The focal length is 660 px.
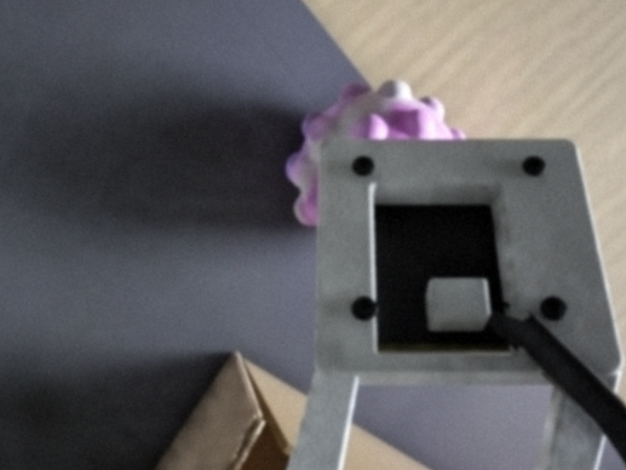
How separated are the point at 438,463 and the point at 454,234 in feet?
0.692

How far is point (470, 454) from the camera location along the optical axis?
30.0 centimetres

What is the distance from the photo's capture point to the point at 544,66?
29.1 centimetres

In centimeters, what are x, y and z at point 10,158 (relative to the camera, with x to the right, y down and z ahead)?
(-10.6, -2.7, 24.0)

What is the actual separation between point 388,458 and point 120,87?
173mm

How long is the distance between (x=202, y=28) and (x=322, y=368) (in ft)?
0.613

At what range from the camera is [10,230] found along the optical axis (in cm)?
24.2

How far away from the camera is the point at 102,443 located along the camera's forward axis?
0.257 metres

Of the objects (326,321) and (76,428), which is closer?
(326,321)

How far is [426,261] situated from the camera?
0.113 metres

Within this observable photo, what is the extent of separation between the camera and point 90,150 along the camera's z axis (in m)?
0.246

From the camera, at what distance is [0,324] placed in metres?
0.244

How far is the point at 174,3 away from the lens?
248 millimetres

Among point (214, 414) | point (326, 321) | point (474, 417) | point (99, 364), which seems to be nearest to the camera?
point (326, 321)

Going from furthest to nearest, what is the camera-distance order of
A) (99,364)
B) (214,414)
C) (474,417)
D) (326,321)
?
(474,417)
(99,364)
(214,414)
(326,321)

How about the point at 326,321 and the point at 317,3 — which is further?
the point at 317,3

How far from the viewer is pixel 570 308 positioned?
0.329ft

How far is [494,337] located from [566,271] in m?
0.015

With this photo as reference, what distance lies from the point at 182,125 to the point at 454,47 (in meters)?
0.118

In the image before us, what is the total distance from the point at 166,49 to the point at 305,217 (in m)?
0.081

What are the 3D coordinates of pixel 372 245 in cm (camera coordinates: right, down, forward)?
(1.0, 0.2, 10.8)

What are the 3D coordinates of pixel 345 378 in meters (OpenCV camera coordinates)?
(0.005, 0.022, 0.098)

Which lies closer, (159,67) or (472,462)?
(159,67)
